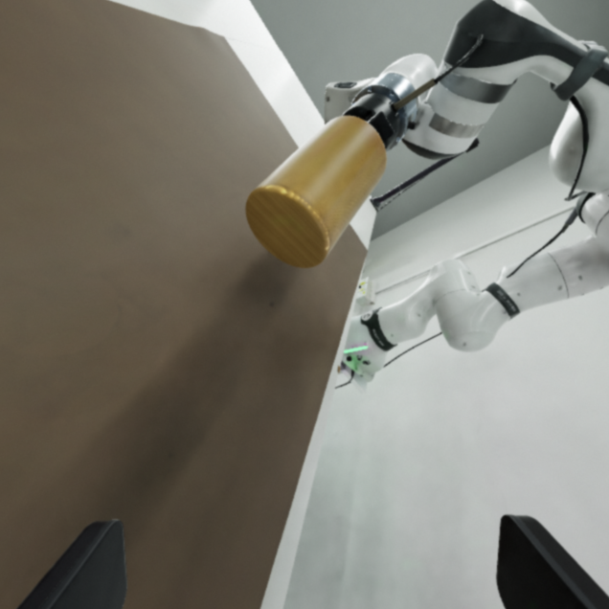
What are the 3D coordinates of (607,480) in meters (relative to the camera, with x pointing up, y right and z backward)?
(-0.407, 0.705, -0.647)

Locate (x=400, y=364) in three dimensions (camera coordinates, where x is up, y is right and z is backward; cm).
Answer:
(-28.6, 46.6, -133.2)

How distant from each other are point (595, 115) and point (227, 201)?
56.9 centimetres

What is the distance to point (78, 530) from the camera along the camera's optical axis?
24.3 cm

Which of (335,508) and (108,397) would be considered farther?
(335,508)

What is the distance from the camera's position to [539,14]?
0.992 ft

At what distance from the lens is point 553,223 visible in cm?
140.2

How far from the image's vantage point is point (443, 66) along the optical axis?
355 mm

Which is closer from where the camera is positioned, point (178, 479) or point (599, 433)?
point (178, 479)

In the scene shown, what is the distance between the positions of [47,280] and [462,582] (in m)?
1.021

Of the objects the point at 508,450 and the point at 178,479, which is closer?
the point at 178,479

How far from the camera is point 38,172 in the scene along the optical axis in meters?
0.309

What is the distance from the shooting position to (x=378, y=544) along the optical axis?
32.98 inches

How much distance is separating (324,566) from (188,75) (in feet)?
4.590

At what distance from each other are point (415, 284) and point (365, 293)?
0.325 m

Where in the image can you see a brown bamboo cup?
(298, 206)

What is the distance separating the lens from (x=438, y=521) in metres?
0.789

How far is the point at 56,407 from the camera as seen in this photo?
0.257m
